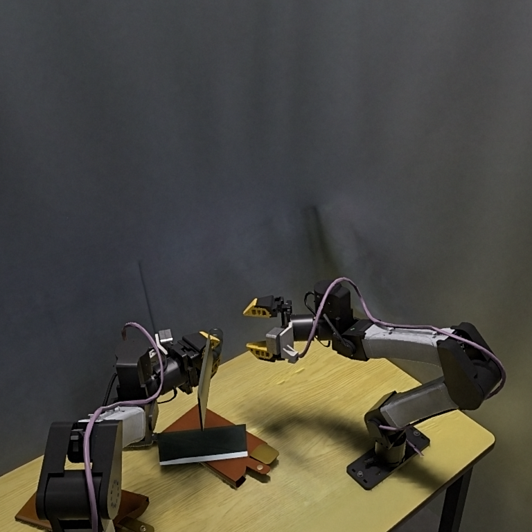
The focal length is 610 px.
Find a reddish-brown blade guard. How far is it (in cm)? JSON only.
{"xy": [231, 469], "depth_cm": 126.3}
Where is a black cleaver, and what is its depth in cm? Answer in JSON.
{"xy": [206, 377], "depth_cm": 108.0}
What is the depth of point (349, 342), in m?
1.19
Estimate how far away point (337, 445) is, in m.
1.35
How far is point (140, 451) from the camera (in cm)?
133.1
